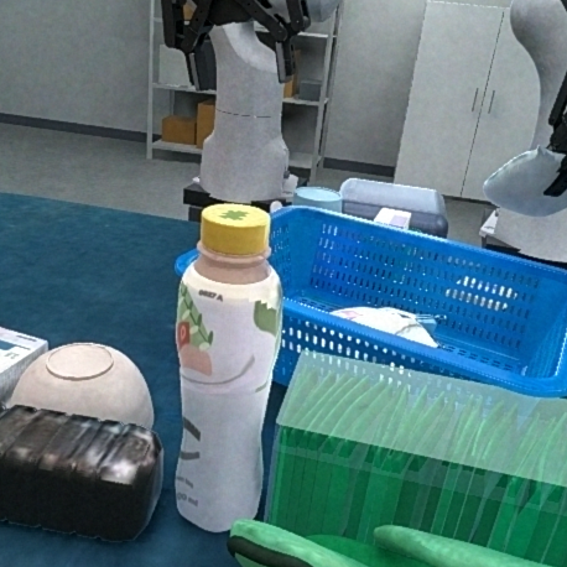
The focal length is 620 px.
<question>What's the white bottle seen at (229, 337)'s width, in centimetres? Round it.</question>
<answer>roughly 6 centimetres</answer>
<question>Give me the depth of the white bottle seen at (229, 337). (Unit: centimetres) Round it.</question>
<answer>Estimated at 35 centimetres.</answer>
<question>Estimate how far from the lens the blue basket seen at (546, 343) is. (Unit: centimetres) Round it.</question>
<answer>Depth: 60 centimetres.</answer>
